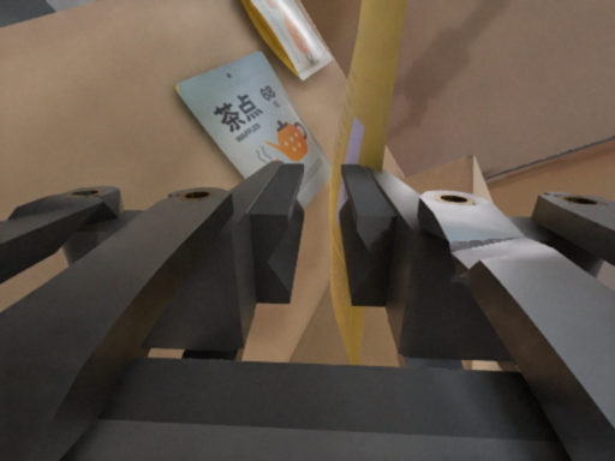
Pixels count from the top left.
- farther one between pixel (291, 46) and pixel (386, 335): pixel (291, 46)
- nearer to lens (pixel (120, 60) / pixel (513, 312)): pixel (513, 312)
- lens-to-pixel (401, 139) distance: 39.2 in
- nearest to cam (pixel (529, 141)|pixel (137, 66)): pixel (137, 66)
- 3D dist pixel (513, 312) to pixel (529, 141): 43.0 in
